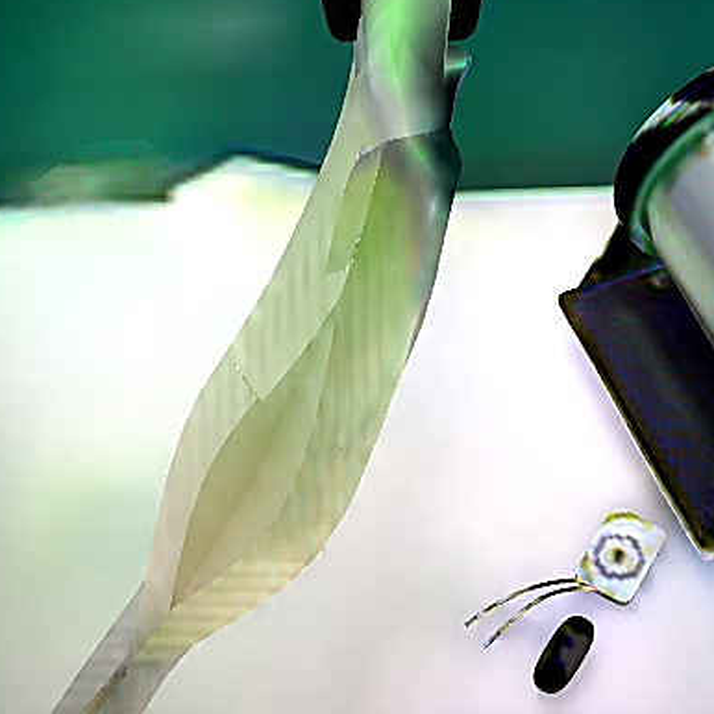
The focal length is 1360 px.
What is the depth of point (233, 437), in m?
0.14
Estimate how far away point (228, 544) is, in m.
0.15
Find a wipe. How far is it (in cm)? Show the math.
Position in the image: (250, 463)
Edge pixels: (234, 337), (390, 402)
Span in the image = sqrt((390 - 234)**2 + (402 - 337)**2) = 169 px
Real span ~ 1.8 cm
Depth = focal length * real span / span in the image = 1360 * 1.8 / 169 = 14.5 cm
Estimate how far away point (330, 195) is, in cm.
14.0
